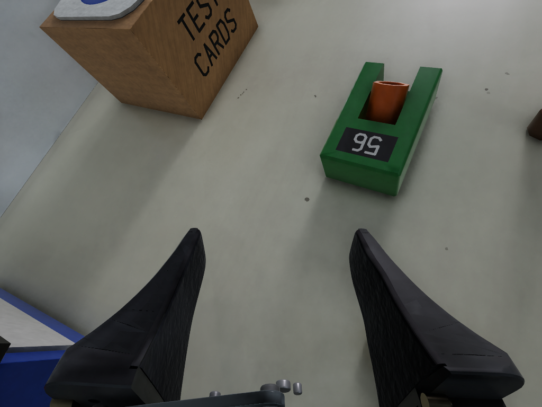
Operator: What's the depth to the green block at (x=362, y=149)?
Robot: approx. 0.190 m
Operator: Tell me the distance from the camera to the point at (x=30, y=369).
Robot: approx. 0.169 m
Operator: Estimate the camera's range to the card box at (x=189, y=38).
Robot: approx. 0.258 m
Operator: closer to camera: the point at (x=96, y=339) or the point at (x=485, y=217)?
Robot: the point at (x=96, y=339)
